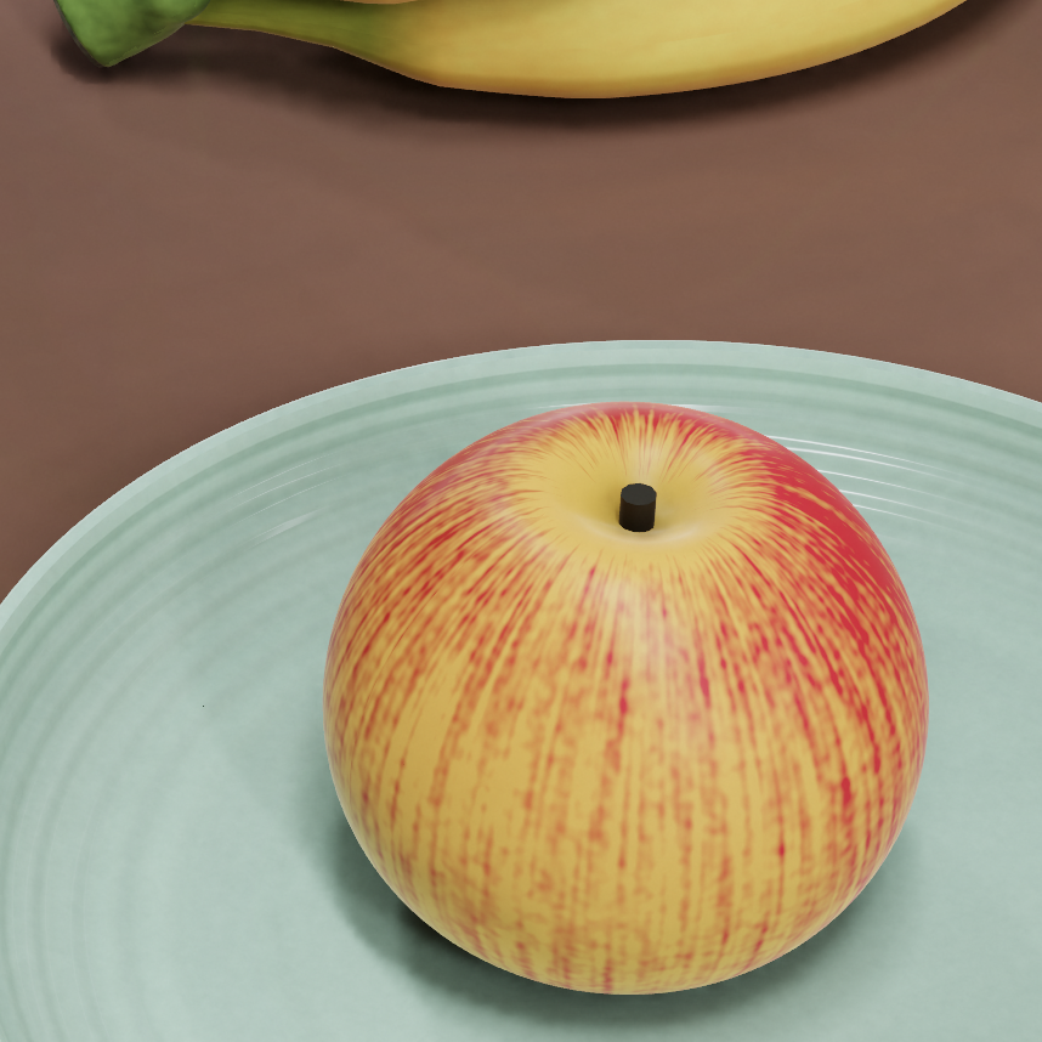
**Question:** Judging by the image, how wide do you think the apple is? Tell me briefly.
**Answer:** Around 2.8 inches across.

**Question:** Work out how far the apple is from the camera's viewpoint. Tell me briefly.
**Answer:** Maybe 17.5 inches.

